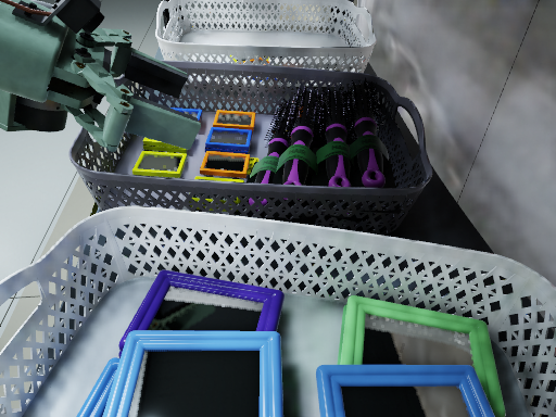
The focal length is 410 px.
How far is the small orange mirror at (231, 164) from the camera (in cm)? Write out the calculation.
Actual span ≈ 5.3 cm
Opposite edges: (202, 162), (248, 166)
Span in pixels = √((248 - 202)² + (166 - 162)²) = 46 px
Distance from the camera = focal length · actual span / span in pixels = 410 · 5.3 / 46 = 47.2 cm
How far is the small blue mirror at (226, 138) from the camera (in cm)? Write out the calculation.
Actual span ≈ 5.3 cm
Opposite edges: (207, 137), (250, 140)
Span in pixels = √((250 - 207)² + (140 - 137)²) = 43 px
Distance from the camera = focal length · actual span / span in pixels = 410 · 5.3 / 43 = 50.5 cm
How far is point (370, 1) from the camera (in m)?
0.806
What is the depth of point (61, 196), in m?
1.807
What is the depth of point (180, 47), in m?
0.593
